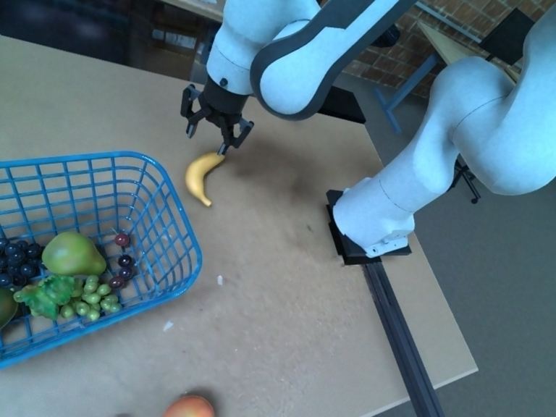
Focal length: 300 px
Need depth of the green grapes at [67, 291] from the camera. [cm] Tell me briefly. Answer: Close to 43.3 centimetres.
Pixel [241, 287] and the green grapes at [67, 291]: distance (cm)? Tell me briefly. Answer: Roughly 29.7 centimetres in a straight line.
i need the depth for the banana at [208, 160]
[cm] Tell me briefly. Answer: The camera is 71.2 centimetres from the banana at [208, 160].
